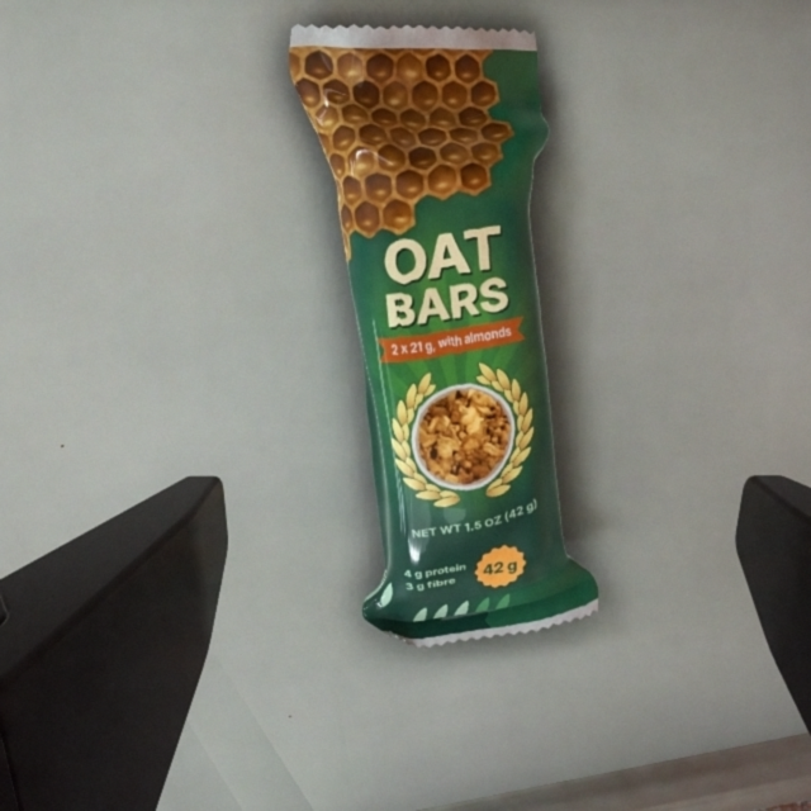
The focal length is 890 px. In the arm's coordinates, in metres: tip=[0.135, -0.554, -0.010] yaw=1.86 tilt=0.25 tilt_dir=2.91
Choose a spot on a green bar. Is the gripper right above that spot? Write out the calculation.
Green bar: pixel (458, 150)
Where the gripper would land: (404, 401)
Error right in the picture ≈ 0.013 m
Error up in the picture ≈ 0.053 m
Picture right, in the arm's axes = (cos(yaw), sin(yaw)) = (cos(1.86), sin(1.86)) = (-0.285, 0.958)
Picture up, in the arm's axes = (-sin(yaw), cos(yaw)) = (-0.958, -0.285)
Move = error right · picture right + error up · picture up = 0.013 · (-0.285, 0.958) + 0.053 · (-0.958, -0.285) = (-0.054, -0.003) m
Goal = tip + move = (0.135, -0.554) + (-0.054, -0.003) = (0.081, -0.557) m
Distance to move = √((-0.054)² + (-0.003)²) = 0.054 m
Lined up (within 0.02 m)? 0.054 ≥ 0.02, so no
